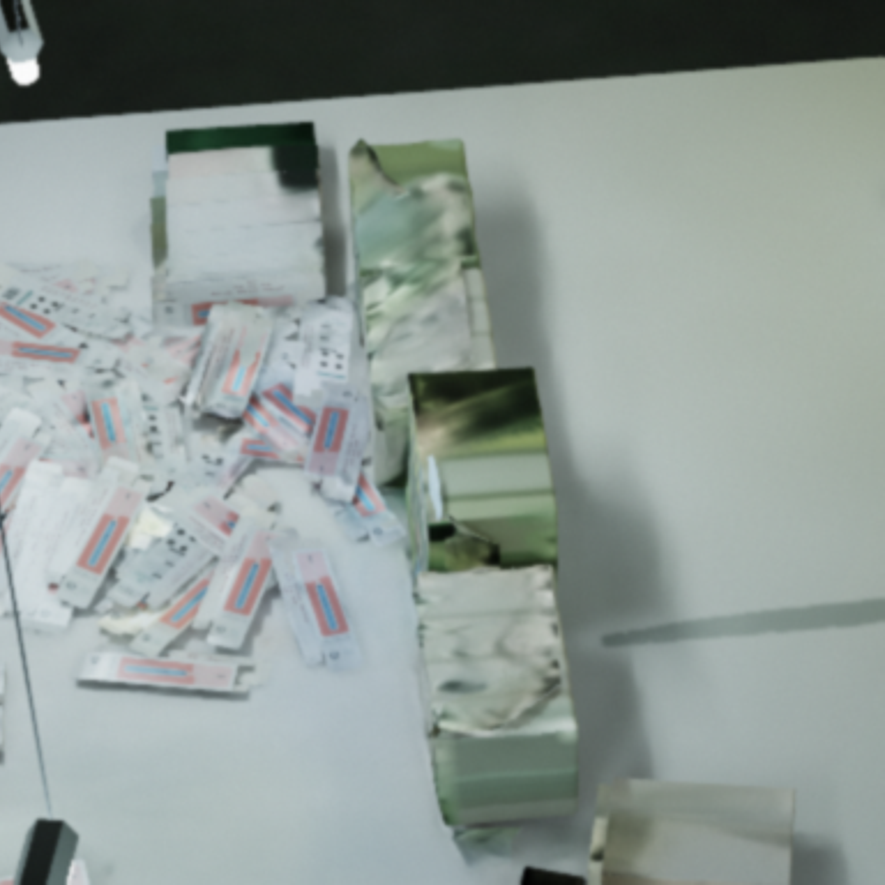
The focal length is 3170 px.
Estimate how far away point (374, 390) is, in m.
4.206
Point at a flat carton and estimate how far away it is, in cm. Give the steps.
Position in the image: (67, 273)
Edges: (51, 285), (98, 271)
Apparent size = sqrt((98 - 51)^2 + (285 - 271)^2) = 49 px
True size ≈ 7.4 cm
Depth = focal length * true size / apparent size = 3170 * 7.4 / 49 = 478.7 cm
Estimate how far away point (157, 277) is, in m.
4.580
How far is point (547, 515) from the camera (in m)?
3.926
